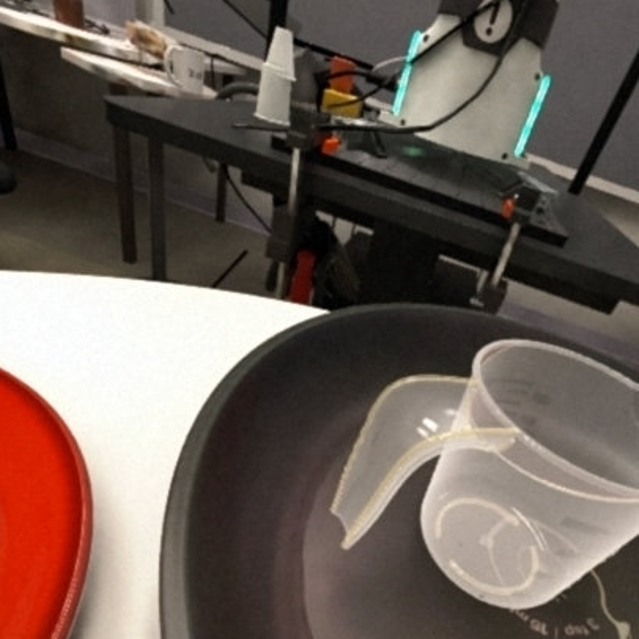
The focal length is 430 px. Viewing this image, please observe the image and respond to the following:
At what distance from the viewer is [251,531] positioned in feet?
0.490

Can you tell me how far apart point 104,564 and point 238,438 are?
64mm

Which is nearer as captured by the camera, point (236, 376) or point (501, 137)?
point (236, 376)

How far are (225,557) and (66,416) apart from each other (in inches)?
4.93

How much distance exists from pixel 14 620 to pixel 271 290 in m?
0.499

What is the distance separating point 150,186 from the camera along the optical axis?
5.376ft

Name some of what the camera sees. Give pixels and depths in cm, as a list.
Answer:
- paper cups (271, 99): 60.0 cm
- clear plastic measuring cup (556, 447): 18.0 cm

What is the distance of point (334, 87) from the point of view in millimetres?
867

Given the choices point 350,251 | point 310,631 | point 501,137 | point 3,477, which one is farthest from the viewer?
point 350,251

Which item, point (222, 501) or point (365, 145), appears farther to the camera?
point (365, 145)

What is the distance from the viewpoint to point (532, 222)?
426 mm

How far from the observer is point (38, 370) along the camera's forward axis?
0.782 ft

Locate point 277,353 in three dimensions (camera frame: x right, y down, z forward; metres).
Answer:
(-0.017, 0.018, 0.195)

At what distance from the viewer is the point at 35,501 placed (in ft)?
0.488

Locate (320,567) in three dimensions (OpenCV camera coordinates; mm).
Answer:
(1, 99, 154)

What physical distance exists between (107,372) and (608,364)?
30.3 cm

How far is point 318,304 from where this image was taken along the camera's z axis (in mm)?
662

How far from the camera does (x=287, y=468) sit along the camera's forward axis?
0.613ft
